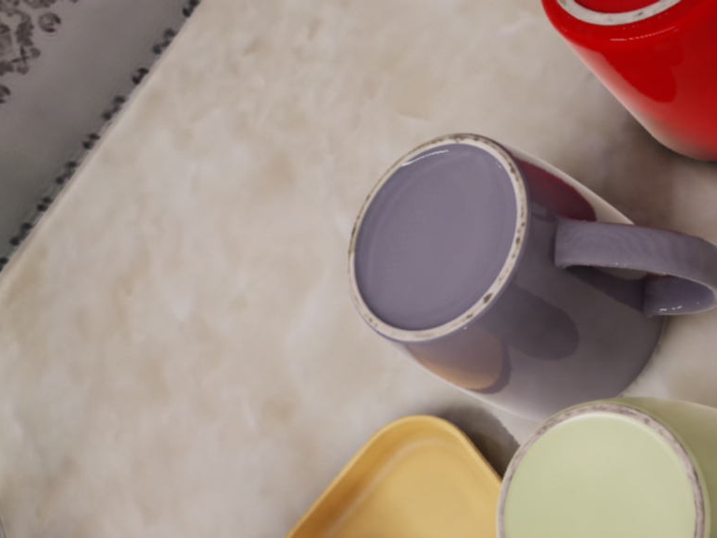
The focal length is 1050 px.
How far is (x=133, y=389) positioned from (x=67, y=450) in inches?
2.30

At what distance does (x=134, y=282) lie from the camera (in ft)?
1.967

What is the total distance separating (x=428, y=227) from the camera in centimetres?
35.5

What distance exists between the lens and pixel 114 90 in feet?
2.417

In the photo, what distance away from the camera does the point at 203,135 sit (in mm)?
603

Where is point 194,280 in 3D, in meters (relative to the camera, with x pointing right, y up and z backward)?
(-0.088, -0.006, -0.564)

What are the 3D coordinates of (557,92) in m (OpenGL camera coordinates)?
(0.084, 0.074, -0.446)

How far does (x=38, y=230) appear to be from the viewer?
68.9 cm

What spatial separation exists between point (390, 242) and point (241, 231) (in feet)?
0.666

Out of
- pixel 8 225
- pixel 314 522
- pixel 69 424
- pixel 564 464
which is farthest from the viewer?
pixel 8 225

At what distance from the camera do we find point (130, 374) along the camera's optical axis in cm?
57.4

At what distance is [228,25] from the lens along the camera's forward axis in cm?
62.4

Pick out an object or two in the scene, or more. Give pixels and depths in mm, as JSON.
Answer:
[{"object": "purple gray mug", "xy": [527, 314], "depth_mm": 331}]

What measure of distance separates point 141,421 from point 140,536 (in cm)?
6.1

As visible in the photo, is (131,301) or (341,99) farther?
(131,301)

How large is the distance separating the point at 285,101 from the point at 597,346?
10.56 inches

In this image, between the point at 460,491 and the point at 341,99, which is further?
the point at 341,99

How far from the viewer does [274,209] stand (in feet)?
1.774
